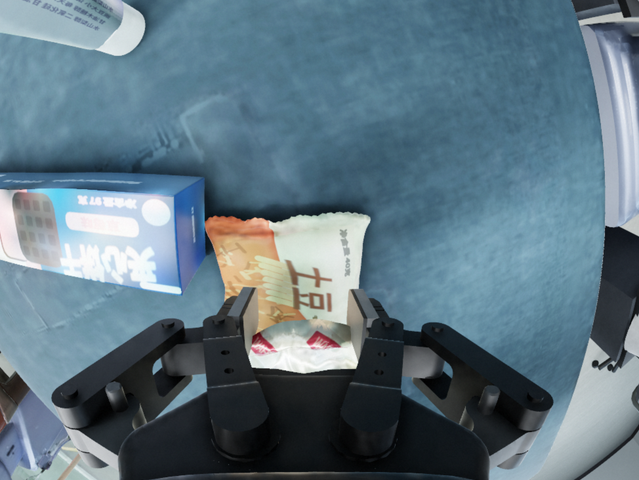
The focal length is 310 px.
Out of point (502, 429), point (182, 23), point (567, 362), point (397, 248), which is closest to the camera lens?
point (502, 429)

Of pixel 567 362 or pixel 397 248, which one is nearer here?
pixel 397 248

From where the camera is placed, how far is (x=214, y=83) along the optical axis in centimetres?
15.7

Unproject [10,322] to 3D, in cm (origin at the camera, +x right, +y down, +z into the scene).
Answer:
(-34.7, 9.3, 21.1)

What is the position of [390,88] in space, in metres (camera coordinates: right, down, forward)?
(0.042, -0.090, 0.164)

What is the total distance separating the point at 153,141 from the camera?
16.6cm

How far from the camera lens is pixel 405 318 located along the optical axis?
22.4 centimetres

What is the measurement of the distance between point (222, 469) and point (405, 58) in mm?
202

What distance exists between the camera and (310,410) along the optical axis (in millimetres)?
66

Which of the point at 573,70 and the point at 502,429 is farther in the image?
the point at 573,70

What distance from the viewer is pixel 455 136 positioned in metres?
0.18

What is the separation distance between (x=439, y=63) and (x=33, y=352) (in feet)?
1.54

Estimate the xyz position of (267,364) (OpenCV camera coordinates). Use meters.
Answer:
(-0.026, 0.062, 0.145)

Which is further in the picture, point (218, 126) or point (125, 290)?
point (125, 290)

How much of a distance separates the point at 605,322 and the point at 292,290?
0.50m

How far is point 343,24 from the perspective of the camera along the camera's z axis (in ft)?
0.49

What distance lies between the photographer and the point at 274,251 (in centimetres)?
17.9

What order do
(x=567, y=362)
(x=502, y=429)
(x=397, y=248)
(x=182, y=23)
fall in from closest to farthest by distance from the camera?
1. (x=502, y=429)
2. (x=182, y=23)
3. (x=397, y=248)
4. (x=567, y=362)

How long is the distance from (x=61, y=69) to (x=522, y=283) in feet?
1.30

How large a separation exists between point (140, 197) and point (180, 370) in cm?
8.4

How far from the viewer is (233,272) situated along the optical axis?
18.9 cm

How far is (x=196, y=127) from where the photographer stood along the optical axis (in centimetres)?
16.6

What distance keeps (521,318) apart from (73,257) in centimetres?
34.9
